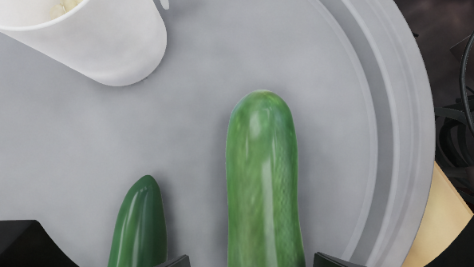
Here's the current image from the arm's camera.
Current distance from fingertips to the black cable at (451, 124) (centimetres)? No need to be exact. Just the number.
Answer:
26
Current distance from fingertips to the large green zucchini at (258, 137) (centimetres)? No need to be exact. Just the number.
Answer:
7
Current distance from fingertips to the spot at (47, 100) (centimetres)? No need to be exact. Just the number.
Answer:
17
Current distance from fingertips to the spot at (149, 95) (centimetres)? No need to be exact. Just the number.
Answer:
12
